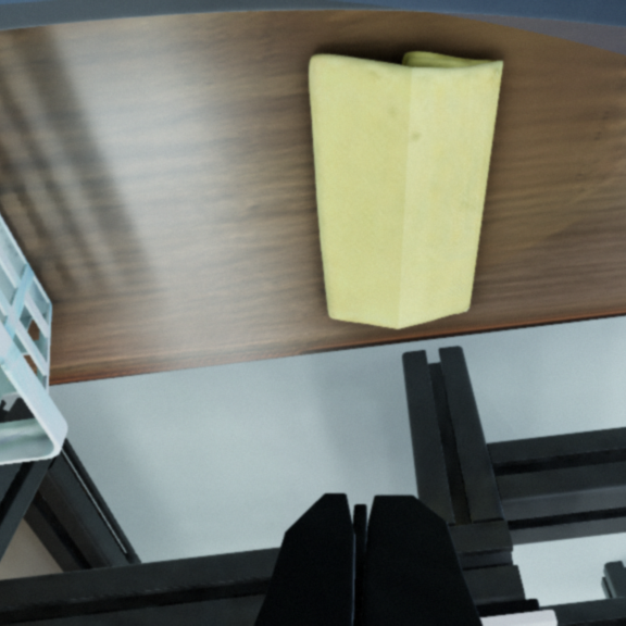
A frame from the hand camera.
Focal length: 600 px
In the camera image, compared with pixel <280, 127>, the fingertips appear lower.
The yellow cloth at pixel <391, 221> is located 138 mm from the end effector's fingertips.
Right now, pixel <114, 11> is 91 mm from the gripper tips.
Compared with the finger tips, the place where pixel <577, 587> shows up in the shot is lower.
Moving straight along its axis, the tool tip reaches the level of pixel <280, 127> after 150 mm.
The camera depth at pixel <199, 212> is 233 mm.
